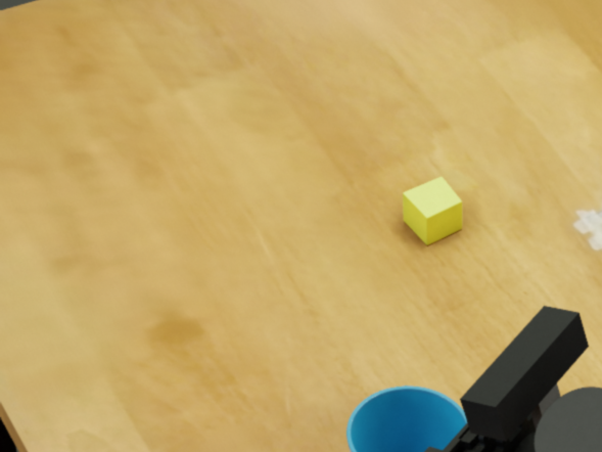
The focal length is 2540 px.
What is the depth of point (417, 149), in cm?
187.1
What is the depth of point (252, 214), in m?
1.82
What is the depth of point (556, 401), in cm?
142.5
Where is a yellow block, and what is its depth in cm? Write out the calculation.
Location: (424, 204)
Edge pixels: (406, 223), (459, 198)
Apparent span = sqrt((459 - 406)^2 + (223 - 198)^2) = 59 px
Physical span ≈ 4.4 cm
Depth = focal length * physical span / apparent span = 2540 * 4.4 / 59 = 189.4 cm
